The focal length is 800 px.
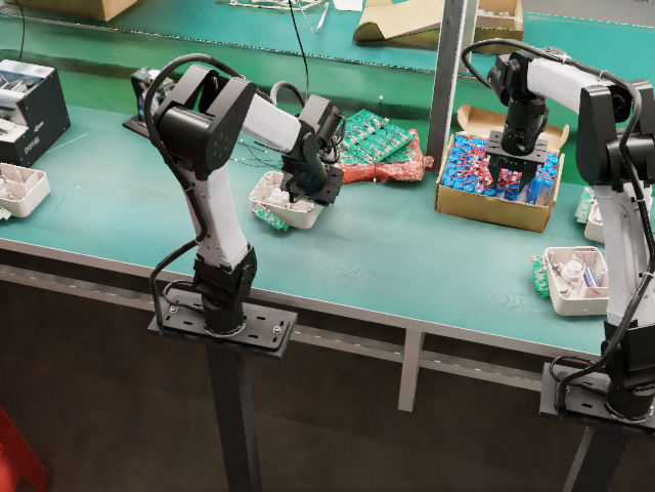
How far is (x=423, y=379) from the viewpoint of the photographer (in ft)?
7.105

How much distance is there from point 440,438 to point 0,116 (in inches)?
50.09

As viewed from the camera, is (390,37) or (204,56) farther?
(390,37)

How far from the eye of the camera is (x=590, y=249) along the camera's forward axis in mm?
1348

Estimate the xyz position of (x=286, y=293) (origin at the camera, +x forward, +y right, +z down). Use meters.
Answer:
(1.355, -0.071, 0.081)

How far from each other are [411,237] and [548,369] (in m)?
0.367

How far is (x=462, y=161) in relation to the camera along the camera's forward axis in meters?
1.515

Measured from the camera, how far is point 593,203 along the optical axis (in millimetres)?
1531

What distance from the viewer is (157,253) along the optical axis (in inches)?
56.23

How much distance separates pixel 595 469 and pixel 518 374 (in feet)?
2.336

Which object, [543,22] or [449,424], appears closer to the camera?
[449,424]

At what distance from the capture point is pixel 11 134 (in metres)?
1.565

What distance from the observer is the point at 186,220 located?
1495mm

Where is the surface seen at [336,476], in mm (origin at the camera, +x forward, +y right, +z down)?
(1926, 21, 556)

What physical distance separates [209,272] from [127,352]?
1.136m

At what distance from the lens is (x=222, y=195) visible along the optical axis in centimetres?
108.7

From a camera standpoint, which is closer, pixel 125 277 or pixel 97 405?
pixel 97 405
